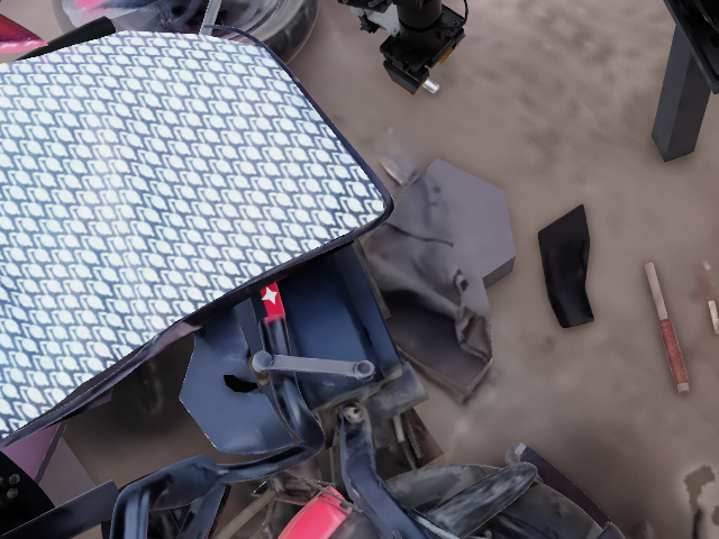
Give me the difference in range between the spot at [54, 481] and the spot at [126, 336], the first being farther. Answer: 0.29 m
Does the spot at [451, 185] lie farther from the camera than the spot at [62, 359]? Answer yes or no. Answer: yes
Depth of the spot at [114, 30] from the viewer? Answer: 1.86 m
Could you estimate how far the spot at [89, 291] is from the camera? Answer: 1.52 m
